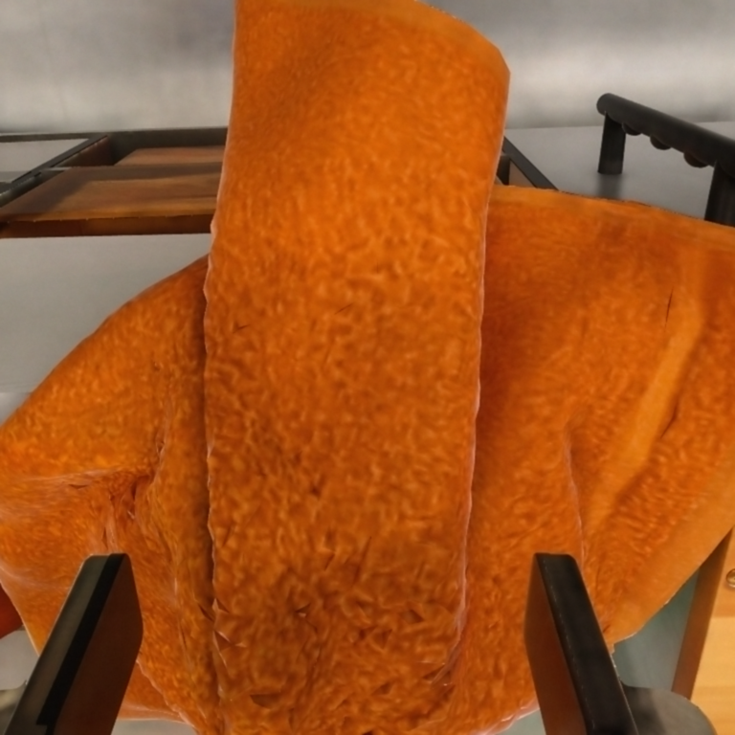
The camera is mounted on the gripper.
Q1. I need to know: is the surface at column 336, row 580 over 0.07 meters from the camera?
A1. yes

Q2. Let me know the depth of the surface at column 351, row 160.
A2. 0.152 meters from the camera.

Q3. Camera-to-surface at column 346, row 46 range?
A3. Roughly 0.157 meters from the viewpoint.

Q4. The surface at column 374, row 461 or the surface at column 566, row 406, which one's closer?
A4. The surface at column 374, row 461 is in front.

Q5. So how far away from us is the surface at column 688, row 489 in this picture?
A5. Looks like 0.196 meters.

Q6. what is distance of the surface at column 171, row 691 to the camera
A6. Maybe 0.207 meters.

Q7. Measure the straight-line distance from the surface at column 351, row 160 to the surface at column 566, row 406.
A7. Roughly 0.082 meters in a straight line.

